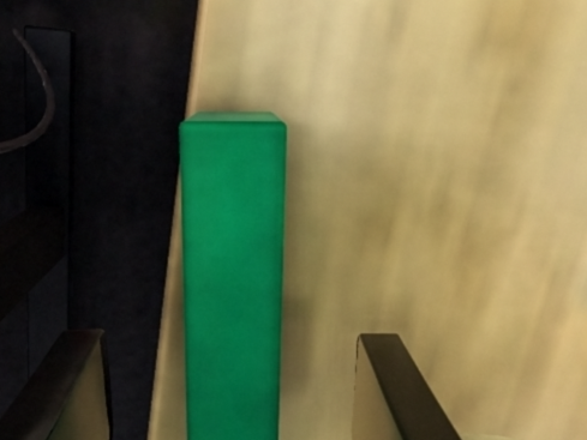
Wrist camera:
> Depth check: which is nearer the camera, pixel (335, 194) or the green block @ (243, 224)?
The green block @ (243, 224).
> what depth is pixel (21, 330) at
About 0.959 m.
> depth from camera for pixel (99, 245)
About 0.939 m.
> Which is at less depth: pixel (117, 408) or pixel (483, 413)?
Pixel (483, 413).
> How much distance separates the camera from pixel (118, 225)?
About 0.935 m.
